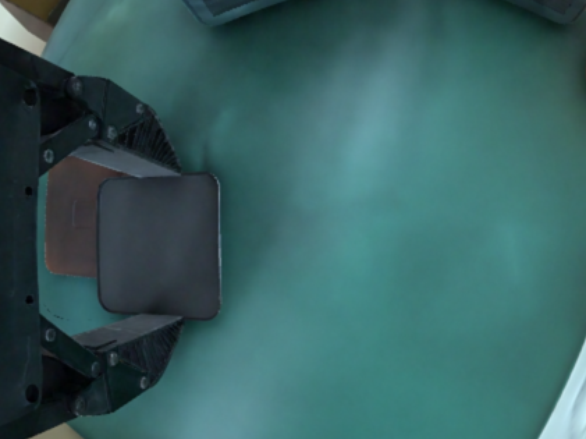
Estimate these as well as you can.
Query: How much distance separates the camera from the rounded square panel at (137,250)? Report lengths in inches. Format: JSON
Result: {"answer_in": 7.3}
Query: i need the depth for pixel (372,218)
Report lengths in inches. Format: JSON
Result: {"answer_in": 6.6}
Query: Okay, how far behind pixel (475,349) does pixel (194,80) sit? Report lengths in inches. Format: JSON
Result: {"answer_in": 1.4}
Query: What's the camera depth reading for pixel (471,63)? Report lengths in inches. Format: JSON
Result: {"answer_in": 6.4}
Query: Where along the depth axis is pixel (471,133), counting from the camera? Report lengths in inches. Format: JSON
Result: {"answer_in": 6.3}
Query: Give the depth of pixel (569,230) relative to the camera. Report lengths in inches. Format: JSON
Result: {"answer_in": 5.8}
